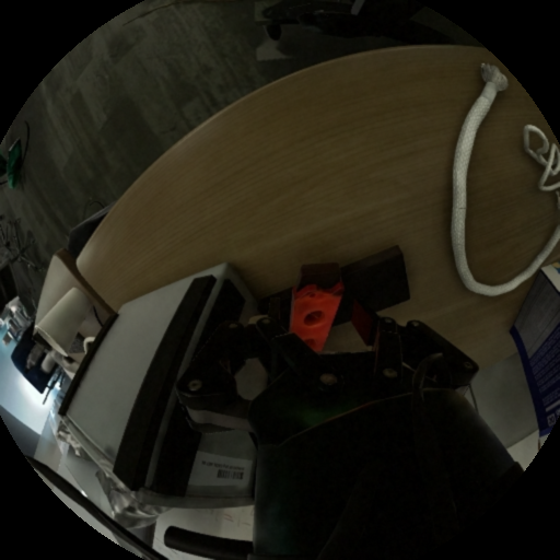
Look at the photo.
### For this image, determine the depth of the white cup seen at <74, 314>. Use centimeters. Just the number.
25.2

### Please tell me the depth of the thick white rope seen at <457, 168> as seen from the camera. Use centimeters. Just the number.
11.2

### Camera distance of the surface at <289, 198>? Use centimeters. Just the number.
16.1

